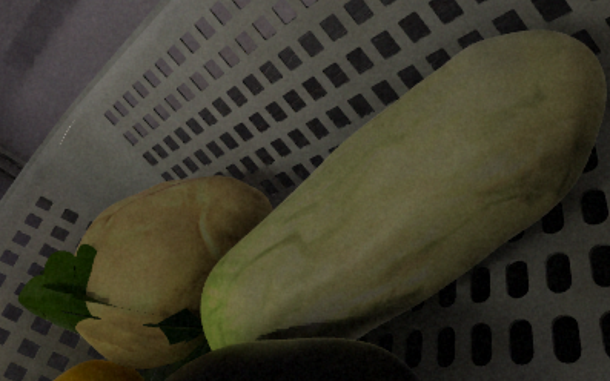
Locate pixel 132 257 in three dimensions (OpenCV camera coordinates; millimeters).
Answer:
(-61, 23, 172)

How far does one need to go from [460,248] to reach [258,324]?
57mm

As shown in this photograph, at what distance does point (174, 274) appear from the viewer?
0.169 metres

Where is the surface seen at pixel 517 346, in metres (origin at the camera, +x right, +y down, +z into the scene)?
(0.050, 0.037, 0.137)

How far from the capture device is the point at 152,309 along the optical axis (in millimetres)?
169

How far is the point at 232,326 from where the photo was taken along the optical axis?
14.9cm

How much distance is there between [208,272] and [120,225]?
0.039m

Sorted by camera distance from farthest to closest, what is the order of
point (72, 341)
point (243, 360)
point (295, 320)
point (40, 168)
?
1. point (72, 341)
2. point (40, 168)
3. point (295, 320)
4. point (243, 360)

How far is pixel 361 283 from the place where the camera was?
0.441 ft

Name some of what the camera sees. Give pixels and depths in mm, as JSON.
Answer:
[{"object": "white plastic basket", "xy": [103, 157], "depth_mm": 249}, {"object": "pale elongated vegetable", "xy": [386, 255], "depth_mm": 131}]

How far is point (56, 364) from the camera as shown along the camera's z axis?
371mm

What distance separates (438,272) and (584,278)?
3.0 cm

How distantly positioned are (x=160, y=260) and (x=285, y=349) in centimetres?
7.0

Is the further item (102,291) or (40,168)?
(40,168)

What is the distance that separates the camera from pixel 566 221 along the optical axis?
0.136 meters

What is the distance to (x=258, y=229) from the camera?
16.1cm

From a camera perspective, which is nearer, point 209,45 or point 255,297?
point 255,297

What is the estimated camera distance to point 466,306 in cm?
14.2
